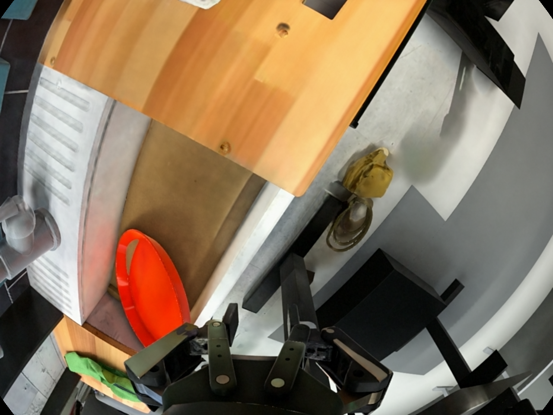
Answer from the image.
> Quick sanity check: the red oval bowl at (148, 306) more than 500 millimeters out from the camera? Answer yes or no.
no
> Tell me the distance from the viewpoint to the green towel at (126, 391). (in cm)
around 25 centimeters
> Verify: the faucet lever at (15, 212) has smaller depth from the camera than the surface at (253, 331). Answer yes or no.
yes
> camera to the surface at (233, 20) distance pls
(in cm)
around 11 centimeters
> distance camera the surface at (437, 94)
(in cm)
around 62 centimeters
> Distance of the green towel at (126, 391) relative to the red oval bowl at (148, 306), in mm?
around 197 millimeters
